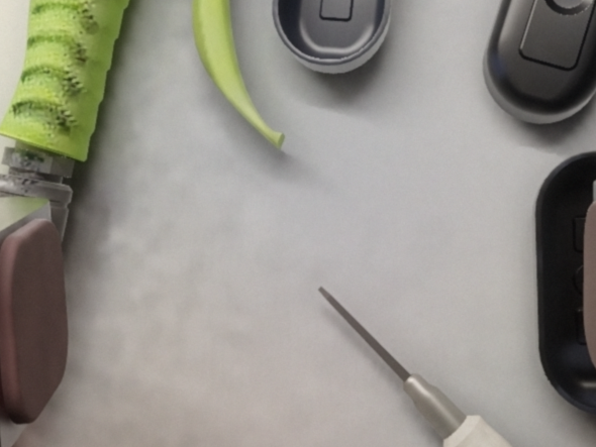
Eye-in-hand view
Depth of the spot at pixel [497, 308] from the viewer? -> Around 193 mm
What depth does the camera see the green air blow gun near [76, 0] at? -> Around 190 mm
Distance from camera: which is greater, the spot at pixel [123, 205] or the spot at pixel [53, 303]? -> The spot at pixel [123, 205]
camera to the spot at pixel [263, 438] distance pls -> Around 200 mm
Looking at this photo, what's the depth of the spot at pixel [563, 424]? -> Around 189 mm
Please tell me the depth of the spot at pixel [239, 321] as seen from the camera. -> Around 202 mm
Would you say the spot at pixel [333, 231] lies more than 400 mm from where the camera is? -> No
